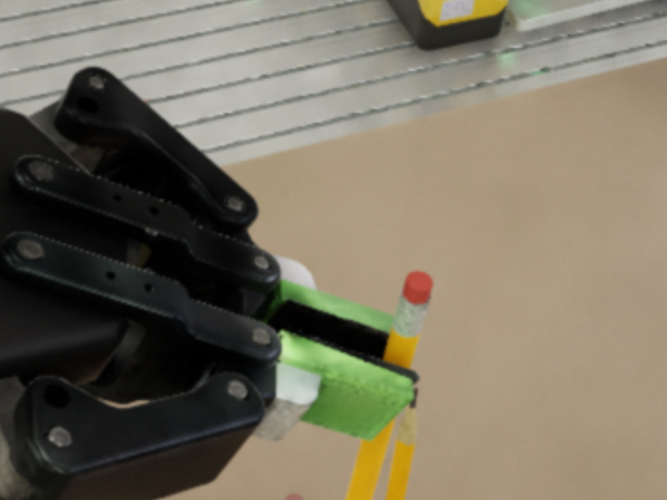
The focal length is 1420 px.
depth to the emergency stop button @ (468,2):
109.3 centimetres.
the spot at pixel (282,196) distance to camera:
82.1 centimetres.
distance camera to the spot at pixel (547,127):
87.7 centimetres.
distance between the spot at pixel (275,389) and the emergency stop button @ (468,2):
80.2 centimetres.
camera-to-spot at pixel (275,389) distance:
33.1 centimetres.
